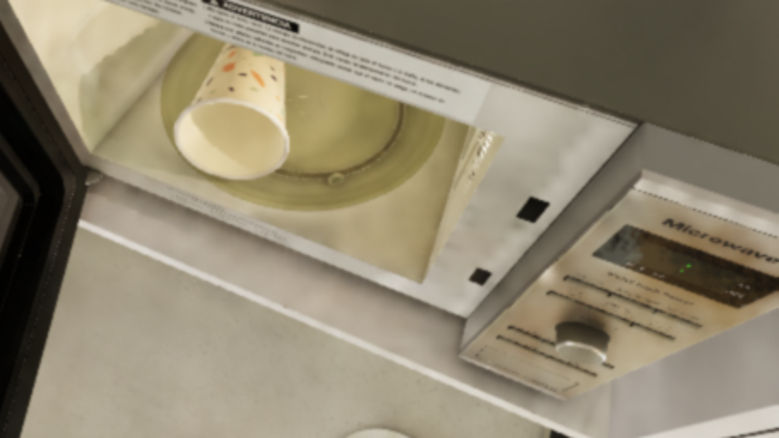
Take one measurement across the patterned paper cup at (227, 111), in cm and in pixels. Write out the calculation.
Physical size: about 7.2 cm
Edge pixels: (193, 100), (285, 130)
Size in the image = sqrt((285 - 193)^2 + (130 - 100)^2) = 97 px
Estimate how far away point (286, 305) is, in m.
0.432
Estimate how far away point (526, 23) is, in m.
0.246
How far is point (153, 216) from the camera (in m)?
0.470
